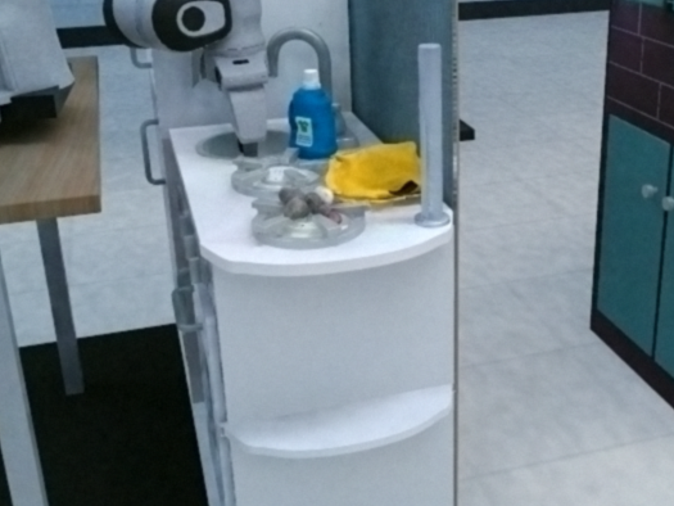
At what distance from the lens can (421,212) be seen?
1.06 m

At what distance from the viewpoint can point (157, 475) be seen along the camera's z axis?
147.9cm

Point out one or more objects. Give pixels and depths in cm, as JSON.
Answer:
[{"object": "blue detergent bottle", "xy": [319, 141], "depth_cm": 125.9}, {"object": "faucet spout", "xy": [302, 34], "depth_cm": 133.8}]

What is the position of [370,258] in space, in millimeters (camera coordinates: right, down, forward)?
(36, 6, 991)

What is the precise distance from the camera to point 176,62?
143.1 cm

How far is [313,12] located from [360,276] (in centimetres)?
54.4

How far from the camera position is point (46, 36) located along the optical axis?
1.08 metres

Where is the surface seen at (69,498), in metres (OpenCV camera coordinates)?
(-0.395, 0.365, 1.442)

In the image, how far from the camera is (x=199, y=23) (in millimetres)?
1216

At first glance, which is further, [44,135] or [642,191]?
[642,191]

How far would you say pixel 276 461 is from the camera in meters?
1.16

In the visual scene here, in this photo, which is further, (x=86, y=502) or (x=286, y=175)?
(x=86, y=502)

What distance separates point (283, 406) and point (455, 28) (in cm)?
48.9

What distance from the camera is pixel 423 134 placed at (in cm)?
102.1

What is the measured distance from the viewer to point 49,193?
91.8 cm

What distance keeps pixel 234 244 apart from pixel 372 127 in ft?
1.47

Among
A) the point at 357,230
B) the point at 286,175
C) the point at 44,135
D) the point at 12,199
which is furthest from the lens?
the point at 286,175

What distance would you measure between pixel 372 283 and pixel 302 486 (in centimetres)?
28.3
